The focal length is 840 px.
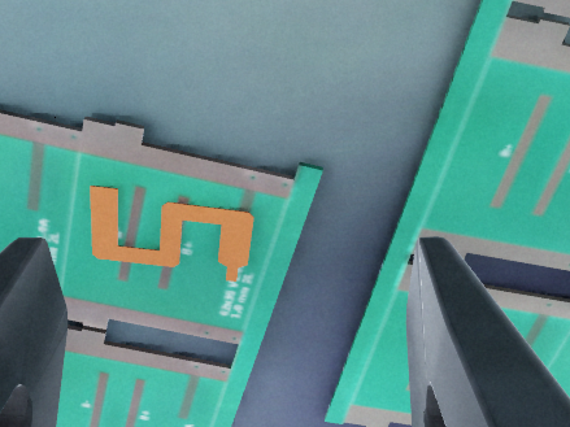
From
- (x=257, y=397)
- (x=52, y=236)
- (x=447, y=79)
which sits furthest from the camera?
(x=257, y=397)

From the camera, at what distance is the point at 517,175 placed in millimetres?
138

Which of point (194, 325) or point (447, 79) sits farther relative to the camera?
point (194, 325)

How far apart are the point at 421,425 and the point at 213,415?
103mm

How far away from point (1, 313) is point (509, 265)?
0.10 meters

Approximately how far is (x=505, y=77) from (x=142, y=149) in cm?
5.9

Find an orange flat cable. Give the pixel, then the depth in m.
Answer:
(231, 244), 0.149 m

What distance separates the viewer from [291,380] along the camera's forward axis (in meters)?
0.18

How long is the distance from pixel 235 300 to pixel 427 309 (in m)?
0.08

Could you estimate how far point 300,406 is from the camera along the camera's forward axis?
0.18 metres

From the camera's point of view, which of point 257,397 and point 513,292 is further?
point 257,397

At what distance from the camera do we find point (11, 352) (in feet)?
0.25

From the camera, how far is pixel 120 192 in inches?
5.64

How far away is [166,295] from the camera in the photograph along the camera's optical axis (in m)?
0.16

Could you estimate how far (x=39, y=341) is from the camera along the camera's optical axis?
0.09 meters

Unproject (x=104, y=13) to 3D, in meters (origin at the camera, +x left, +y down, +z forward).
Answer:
(0.027, -0.030, 0.124)

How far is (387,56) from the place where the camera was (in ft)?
0.42

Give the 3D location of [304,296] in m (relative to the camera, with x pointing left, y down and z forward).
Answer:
(-0.004, 0.016, 0.161)
